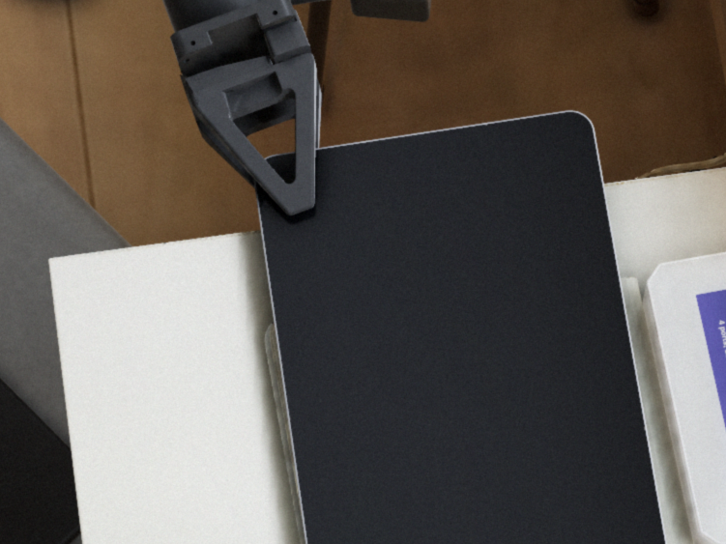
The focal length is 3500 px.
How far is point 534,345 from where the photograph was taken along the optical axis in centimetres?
179.6

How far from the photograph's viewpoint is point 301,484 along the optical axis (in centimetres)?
177.9

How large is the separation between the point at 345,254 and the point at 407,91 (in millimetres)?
887

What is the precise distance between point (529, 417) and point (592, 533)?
6.8cm

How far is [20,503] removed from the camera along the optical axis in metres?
2.39

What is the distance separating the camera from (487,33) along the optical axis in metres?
2.70

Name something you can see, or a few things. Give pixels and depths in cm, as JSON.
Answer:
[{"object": "tablet", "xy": [511, 452], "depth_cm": 178.0}, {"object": "power cord", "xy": [665, 169], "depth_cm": 253.1}]

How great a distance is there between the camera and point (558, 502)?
177.1 centimetres

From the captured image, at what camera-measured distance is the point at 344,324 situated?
1.80m

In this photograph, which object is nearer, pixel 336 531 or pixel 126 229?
pixel 336 531

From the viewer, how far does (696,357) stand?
1773 millimetres

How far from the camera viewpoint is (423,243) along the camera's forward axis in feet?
5.95

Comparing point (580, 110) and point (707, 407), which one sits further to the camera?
point (580, 110)

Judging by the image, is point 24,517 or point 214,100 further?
point 24,517

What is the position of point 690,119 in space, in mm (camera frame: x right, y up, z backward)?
(251, 117, -2682)

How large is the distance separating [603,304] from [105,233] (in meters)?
0.73

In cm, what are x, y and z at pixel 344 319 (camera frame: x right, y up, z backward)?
(-0.9, -2.4, -180.4)

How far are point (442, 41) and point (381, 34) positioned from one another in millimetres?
47
